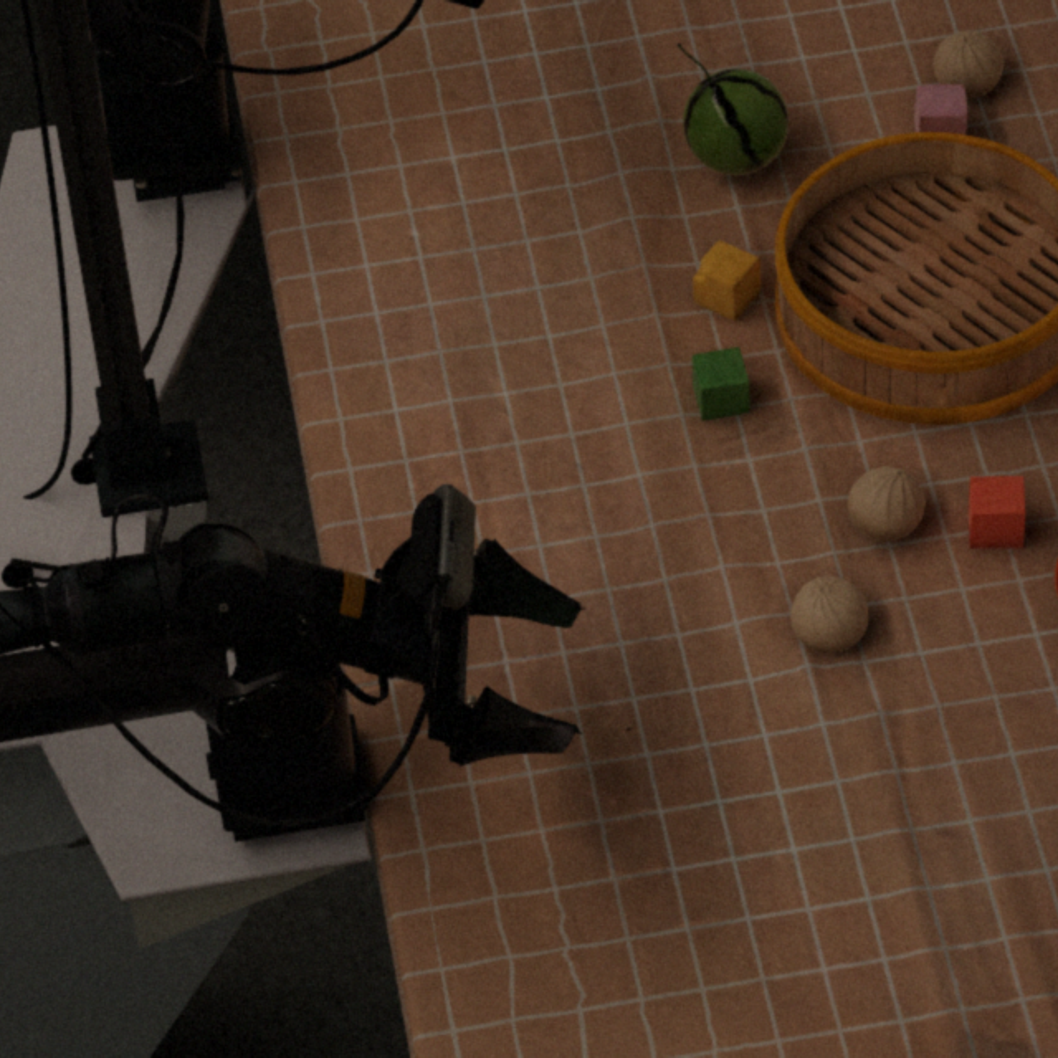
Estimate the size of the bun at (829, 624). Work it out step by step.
Physical span ≈ 5.2 cm
Edge pixels: (829, 575), (829, 652)
Span in pixels = 652 − 575 = 77 px
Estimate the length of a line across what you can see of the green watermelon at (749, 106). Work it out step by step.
Physical span ≈ 7.4 cm
Edge pixels: (684, 110), (786, 104)
Span in pixels = √((786 − 684)² + (110 − 104)²) = 102 px
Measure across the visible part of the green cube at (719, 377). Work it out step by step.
Physical span ≈ 4.7 cm
Edge pixels: (715, 350), (726, 416)
Span in pixels = √((726 − 715)² + (416 − 350)²) = 67 px
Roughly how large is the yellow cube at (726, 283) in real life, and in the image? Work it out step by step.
Physical span ≈ 4.8 cm
Edge pixels: (714, 312), (742, 250)
Span in pixels = √((742 − 714)² + (312 − 250)²) = 68 px
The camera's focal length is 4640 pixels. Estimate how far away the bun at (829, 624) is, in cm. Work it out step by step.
Depth = focal length × physical span ÷ span in pixels = 4640 × 5.2 ÷ 77 = 313.4 cm
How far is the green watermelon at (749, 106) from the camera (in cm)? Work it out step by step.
Depth = focal length × physical span ÷ span in pixels = 4640 × 7.4 ÷ 102 = 336.6 cm
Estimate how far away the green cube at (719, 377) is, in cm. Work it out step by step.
Depth = focal length × physical span ÷ span in pixels = 4640 × 4.7 ÷ 67 = 325.5 cm
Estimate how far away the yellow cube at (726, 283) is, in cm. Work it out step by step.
Depth = focal length × physical span ÷ span in pixels = 4640 × 4.8 ÷ 68 = 327.5 cm
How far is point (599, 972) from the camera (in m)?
2.923
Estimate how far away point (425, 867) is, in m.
2.983
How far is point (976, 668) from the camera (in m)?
3.067
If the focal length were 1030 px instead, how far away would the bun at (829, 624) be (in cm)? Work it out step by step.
Depth = focal length × physical span ÷ span in pixels = 1030 × 5.2 ÷ 77 = 69.6 cm
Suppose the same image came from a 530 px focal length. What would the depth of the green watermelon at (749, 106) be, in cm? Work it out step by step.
Depth = focal length × physical span ÷ span in pixels = 530 × 7.4 ÷ 102 = 38.5 cm
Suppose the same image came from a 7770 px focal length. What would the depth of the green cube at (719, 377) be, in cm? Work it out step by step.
Depth = focal length × physical span ÷ span in pixels = 7770 × 4.7 ÷ 67 = 545.1 cm
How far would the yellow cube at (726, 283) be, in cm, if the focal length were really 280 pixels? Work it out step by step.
Depth = focal length × physical span ÷ span in pixels = 280 × 4.8 ÷ 68 = 19.8 cm
